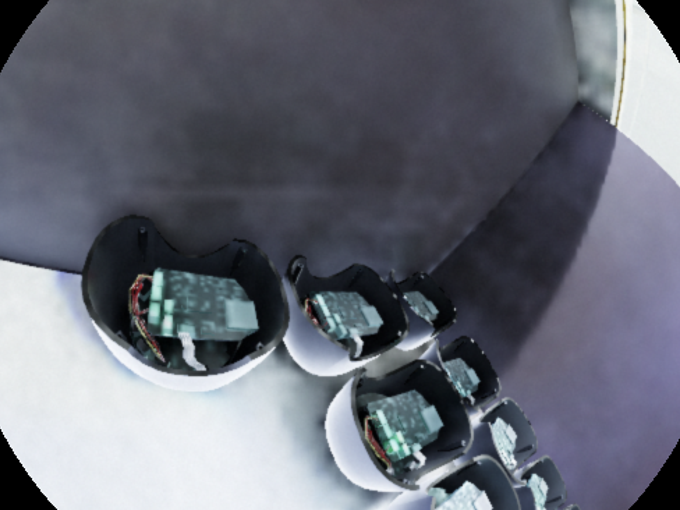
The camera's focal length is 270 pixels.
depth of the spot at pixel column 232, row 225: 13 cm
depth of the spot at pixel column 169, row 240: 12 cm
depth of the spot at pixel column 503, row 325: 24 cm
